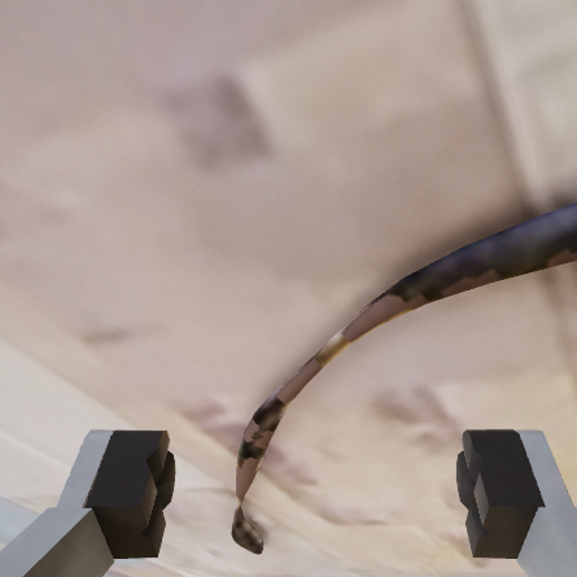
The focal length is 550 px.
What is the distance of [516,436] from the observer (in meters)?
0.105

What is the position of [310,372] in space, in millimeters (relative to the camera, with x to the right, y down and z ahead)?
(7, 26, 173)

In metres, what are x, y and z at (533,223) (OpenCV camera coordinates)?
(0.051, -0.013, 0.109)

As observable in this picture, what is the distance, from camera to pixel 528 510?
9.5cm

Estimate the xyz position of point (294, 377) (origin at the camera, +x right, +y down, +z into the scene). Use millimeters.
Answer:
(2, 28, 179)

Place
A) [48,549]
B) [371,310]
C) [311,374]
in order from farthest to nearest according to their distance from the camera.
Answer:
1. [311,374]
2. [371,310]
3. [48,549]

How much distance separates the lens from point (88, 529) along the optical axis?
99mm

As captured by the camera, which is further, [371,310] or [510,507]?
[371,310]

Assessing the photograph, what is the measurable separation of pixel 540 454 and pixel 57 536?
0.084 meters

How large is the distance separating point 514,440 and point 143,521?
6.9 cm

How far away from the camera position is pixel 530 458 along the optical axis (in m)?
0.101

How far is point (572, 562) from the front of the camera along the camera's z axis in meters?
0.090

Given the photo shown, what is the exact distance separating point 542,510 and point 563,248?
50 mm

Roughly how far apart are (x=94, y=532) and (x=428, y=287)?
84 mm

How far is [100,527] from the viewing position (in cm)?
10.2

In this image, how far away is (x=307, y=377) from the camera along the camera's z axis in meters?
0.176

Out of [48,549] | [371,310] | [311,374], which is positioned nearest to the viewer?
[48,549]

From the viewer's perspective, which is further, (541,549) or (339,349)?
(339,349)

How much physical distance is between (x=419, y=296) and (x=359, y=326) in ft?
0.073

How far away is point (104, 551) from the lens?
4.15 inches

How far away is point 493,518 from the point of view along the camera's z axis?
0.318 feet

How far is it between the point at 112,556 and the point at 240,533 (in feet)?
0.780

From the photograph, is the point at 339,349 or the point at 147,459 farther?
the point at 339,349
